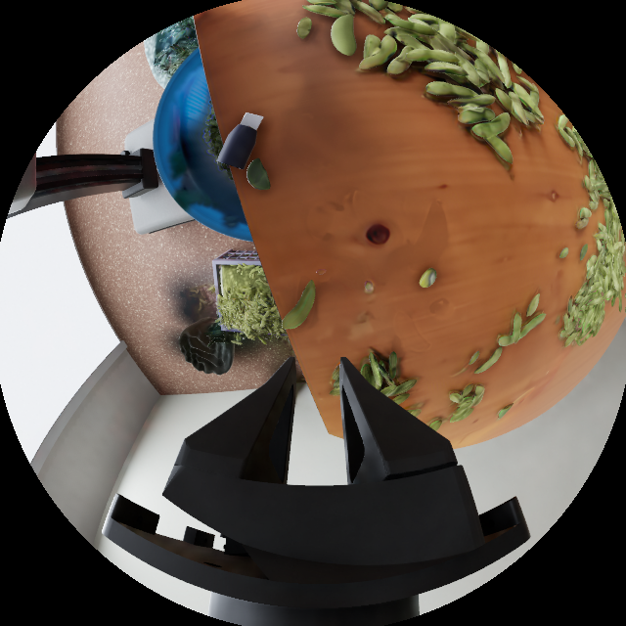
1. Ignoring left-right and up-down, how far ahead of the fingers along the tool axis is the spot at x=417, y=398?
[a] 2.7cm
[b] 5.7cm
b
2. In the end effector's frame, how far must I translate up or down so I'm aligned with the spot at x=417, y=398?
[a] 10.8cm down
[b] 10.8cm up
a
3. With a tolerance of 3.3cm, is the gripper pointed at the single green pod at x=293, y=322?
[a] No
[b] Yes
b
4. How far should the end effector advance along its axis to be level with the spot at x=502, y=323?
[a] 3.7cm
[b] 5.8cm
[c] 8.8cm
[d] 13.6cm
b
